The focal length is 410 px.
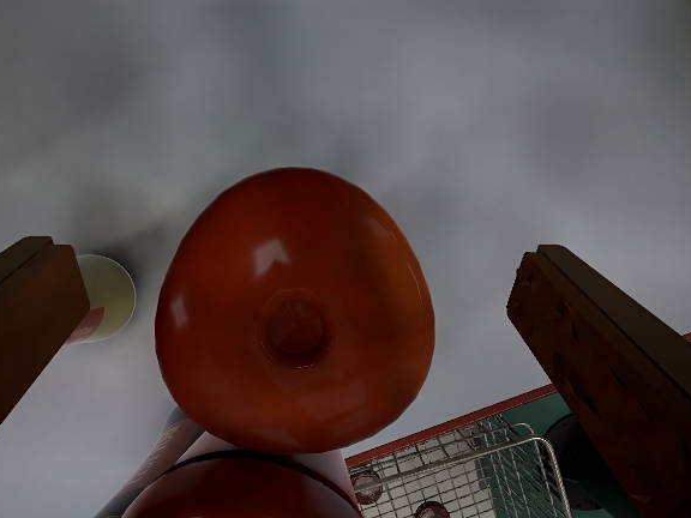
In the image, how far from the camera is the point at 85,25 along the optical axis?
17.6cm

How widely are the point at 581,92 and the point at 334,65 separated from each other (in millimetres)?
116

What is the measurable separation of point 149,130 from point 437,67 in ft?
0.440

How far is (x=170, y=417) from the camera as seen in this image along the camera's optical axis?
168 millimetres

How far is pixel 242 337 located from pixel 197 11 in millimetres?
183

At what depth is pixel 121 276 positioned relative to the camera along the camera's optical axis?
0.560 feet

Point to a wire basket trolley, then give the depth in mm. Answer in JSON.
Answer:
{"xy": [434, 465], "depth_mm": 509}

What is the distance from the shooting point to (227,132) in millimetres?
183

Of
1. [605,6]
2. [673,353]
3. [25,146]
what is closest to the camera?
[673,353]

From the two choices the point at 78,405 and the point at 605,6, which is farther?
the point at 605,6

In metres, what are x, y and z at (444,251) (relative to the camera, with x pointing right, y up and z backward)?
(0.045, 0.004, -0.194)

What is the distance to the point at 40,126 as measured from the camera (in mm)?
175

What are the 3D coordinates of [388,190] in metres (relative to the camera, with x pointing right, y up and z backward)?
(0.019, 0.032, -0.191)

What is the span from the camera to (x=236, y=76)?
7.21 inches

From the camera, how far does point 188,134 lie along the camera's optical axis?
0.182 m

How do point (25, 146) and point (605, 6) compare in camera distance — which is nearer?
point (25, 146)

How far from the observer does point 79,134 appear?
0.177m

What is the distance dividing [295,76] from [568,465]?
3.888 ft
